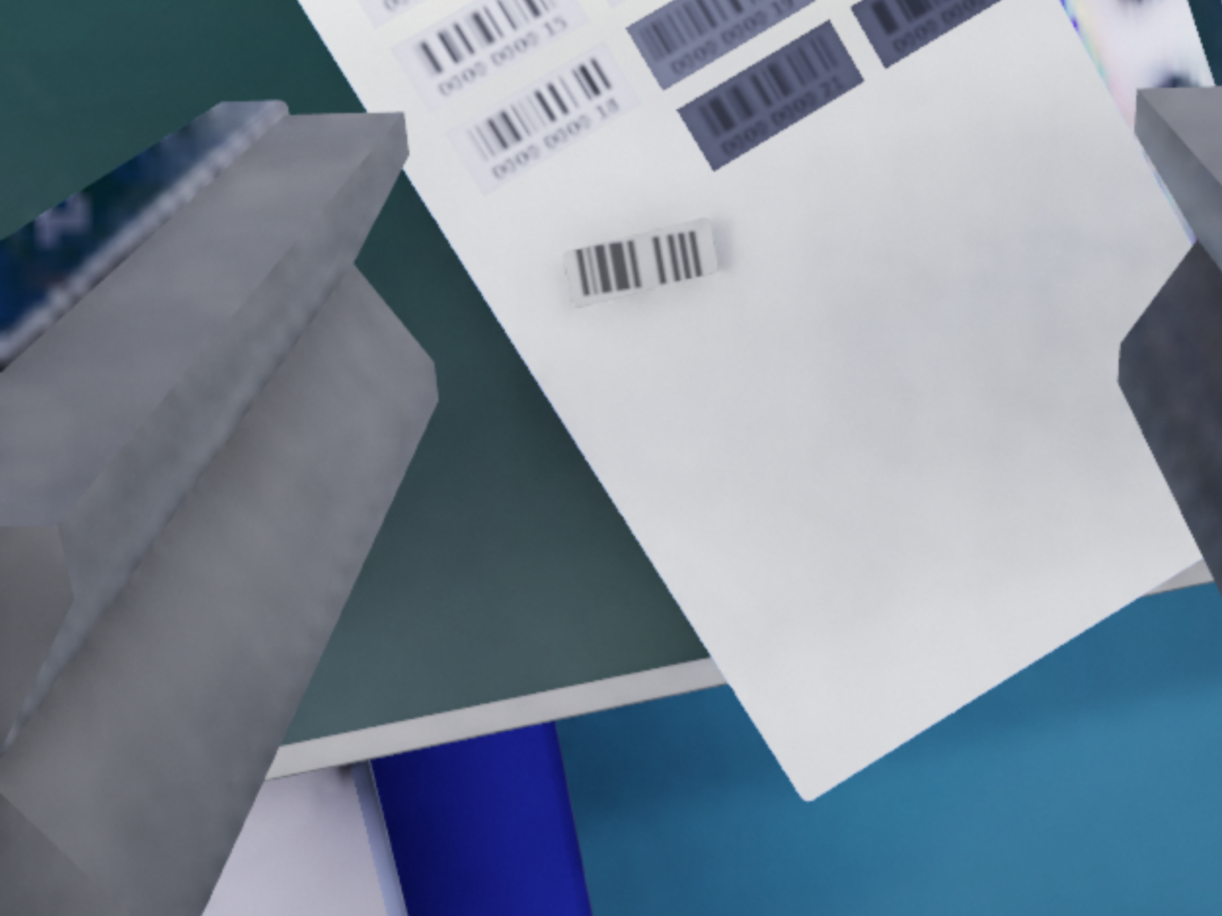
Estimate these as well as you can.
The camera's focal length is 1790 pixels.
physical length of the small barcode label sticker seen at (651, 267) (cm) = 1.8
